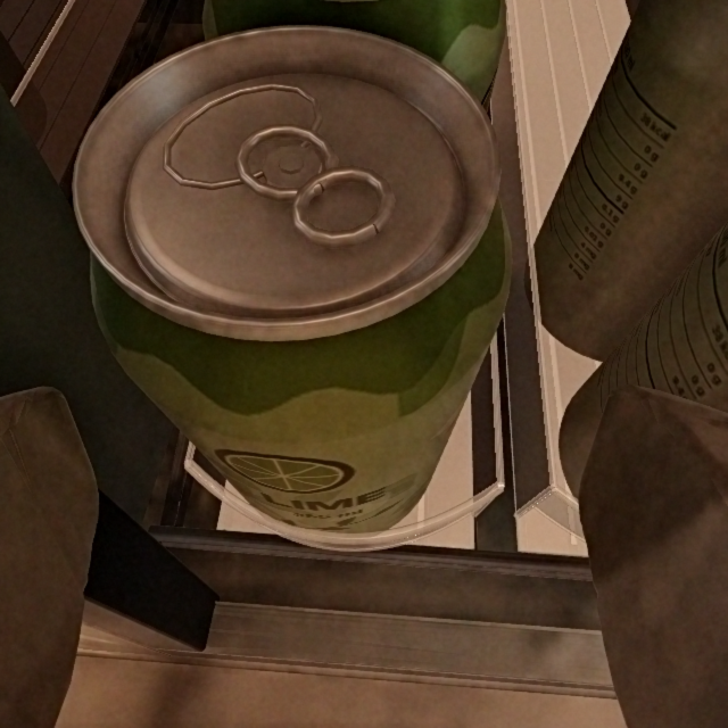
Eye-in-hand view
pixel column 14, row 180 minus pixel column 284, row 257 depth (cm):
4
pixel column 688, row 295 or pixel column 42, row 659 nearer camera:
pixel column 42, row 659
depth at pixel column 30, row 530 (cm):
6
